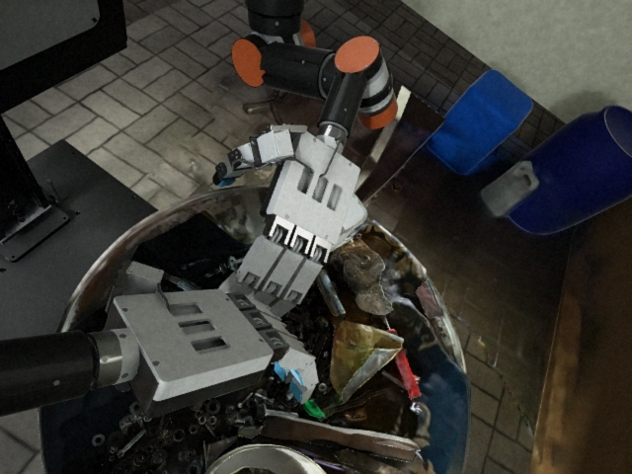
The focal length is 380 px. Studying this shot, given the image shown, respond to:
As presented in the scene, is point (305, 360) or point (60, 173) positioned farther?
point (60, 173)

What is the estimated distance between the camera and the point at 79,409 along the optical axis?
1.445 ft

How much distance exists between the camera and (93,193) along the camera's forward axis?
1100 millimetres

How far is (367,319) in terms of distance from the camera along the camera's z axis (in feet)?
2.008

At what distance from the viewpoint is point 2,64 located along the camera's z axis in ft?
1.256

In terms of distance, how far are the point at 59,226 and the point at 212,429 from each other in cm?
81.5

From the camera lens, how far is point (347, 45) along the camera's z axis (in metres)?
0.552

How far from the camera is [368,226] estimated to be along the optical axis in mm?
697

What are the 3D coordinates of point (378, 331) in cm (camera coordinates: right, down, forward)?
(9.6, 14.5, 59.0)

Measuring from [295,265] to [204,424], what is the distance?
23.0cm

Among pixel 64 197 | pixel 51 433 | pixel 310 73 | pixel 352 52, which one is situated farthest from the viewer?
pixel 64 197

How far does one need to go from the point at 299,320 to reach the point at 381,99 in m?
0.353

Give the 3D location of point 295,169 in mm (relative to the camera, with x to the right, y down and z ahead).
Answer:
(-24, -81, 462)

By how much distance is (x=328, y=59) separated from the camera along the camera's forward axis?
0.606 meters

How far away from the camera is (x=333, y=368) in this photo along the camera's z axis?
54.9 centimetres

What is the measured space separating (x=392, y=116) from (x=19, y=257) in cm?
95.6

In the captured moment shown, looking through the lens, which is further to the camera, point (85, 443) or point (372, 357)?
point (372, 357)
